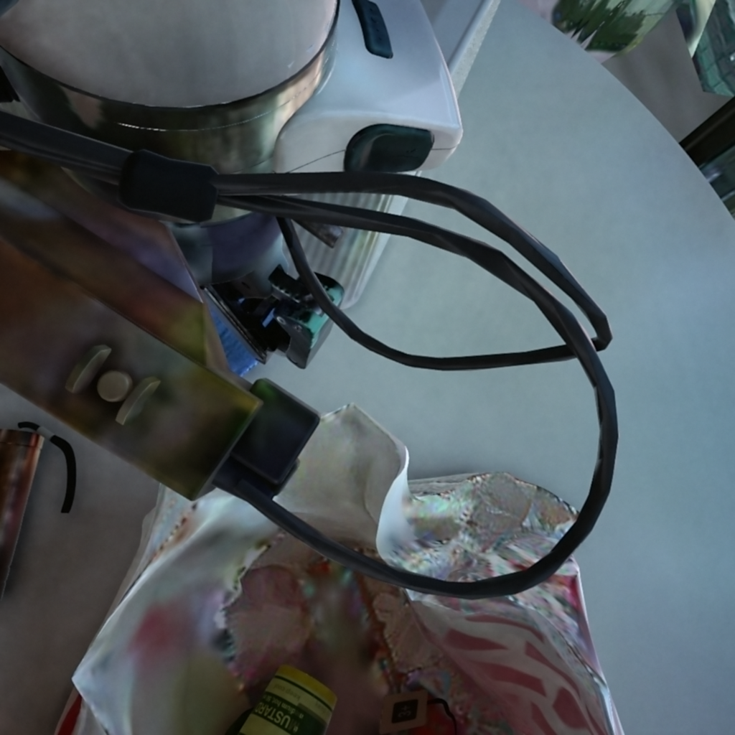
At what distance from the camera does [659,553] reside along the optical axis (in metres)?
0.399

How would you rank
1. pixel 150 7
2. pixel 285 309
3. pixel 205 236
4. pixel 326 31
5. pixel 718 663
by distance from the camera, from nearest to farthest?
1. pixel 150 7
2. pixel 326 31
3. pixel 205 236
4. pixel 285 309
5. pixel 718 663

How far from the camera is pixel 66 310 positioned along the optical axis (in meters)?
0.134

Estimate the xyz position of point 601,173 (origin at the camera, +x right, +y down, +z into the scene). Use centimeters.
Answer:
(23.9, -19.8, 51.2)

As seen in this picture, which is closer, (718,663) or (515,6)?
(718,663)

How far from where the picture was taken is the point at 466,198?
0.344 ft

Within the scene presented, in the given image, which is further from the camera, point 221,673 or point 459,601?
point 221,673

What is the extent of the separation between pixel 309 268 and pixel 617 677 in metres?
0.373

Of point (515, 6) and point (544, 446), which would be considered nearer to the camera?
point (544, 446)

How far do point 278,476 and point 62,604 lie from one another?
0.753 ft

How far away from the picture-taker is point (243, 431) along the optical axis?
13.9 centimetres

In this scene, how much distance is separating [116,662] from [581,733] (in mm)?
241

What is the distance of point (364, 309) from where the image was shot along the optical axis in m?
0.391

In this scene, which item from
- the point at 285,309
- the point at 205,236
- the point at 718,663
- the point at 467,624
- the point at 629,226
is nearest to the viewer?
the point at 205,236

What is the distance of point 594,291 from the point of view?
1.515ft

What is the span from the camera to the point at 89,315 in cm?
13.4

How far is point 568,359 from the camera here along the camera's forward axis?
0.528ft

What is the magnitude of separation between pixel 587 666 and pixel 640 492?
0.237m

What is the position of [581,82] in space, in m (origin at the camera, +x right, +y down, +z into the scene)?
(0.233, -0.310, 0.546)

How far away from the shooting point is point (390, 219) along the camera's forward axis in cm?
11.6

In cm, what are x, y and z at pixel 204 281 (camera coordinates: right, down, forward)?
(-6.5, -3.4, 20.1)

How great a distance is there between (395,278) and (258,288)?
0.199m

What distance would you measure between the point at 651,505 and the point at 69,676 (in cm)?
42.2
